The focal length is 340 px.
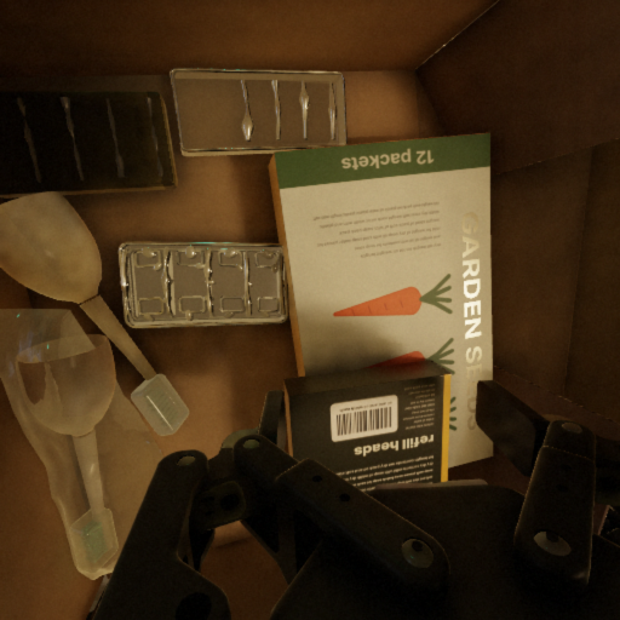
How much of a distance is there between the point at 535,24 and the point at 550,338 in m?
0.181

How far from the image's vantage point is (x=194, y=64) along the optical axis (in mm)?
162

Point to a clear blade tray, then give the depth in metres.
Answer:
(178, 271), 0.170 metres

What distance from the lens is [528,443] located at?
119 millimetres

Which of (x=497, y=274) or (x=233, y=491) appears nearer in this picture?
(x=233, y=491)

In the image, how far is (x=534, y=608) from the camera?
0.199ft

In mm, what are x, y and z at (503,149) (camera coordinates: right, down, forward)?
(101, -84, 181)

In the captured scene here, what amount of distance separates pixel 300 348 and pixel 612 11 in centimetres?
17.6

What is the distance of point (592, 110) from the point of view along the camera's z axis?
0.463 ft

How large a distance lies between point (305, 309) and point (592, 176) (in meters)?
0.191

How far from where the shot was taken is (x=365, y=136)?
19.6 centimetres

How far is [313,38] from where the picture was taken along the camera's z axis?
0.505ft

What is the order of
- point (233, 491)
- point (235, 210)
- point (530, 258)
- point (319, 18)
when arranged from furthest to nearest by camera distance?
point (530, 258) → point (235, 210) → point (319, 18) → point (233, 491)

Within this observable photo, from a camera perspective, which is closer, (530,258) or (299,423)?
(299,423)

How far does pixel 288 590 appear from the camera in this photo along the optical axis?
66 millimetres

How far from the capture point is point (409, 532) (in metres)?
0.069

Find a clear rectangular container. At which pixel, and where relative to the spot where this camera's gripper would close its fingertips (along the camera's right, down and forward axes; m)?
(235, 96), offset (-0.067, -0.144, 0.000)

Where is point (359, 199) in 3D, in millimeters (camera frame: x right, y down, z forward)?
(24, -54, 167)

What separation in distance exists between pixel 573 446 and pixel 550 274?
0.160 meters

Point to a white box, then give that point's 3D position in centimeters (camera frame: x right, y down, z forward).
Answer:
[360,276], at (2.5, -1.7, 17.4)
